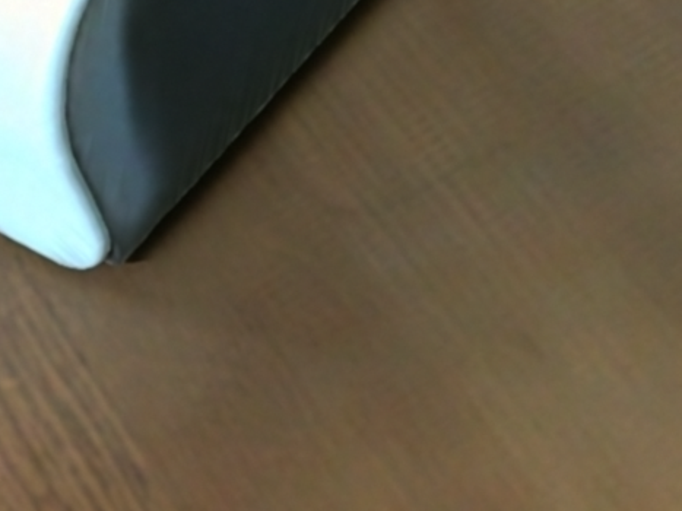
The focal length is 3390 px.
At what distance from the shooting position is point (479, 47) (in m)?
0.526

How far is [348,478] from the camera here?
1.587 feet

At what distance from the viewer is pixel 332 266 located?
50.8cm

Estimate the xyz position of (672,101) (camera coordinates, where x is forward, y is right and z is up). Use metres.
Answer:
(0.510, 0.050, 0.023)

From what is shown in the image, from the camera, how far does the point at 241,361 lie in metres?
0.501

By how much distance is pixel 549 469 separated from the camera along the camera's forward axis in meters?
0.476

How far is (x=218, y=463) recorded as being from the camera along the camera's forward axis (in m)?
0.491

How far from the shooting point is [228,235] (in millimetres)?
516

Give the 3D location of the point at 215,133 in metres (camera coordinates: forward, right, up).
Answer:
(0.513, -0.019, 0.018)

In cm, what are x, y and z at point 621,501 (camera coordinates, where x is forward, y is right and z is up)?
(47.0, 3.9, -3.4)

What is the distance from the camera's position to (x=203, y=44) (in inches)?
19.67

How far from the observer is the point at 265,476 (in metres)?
0.488
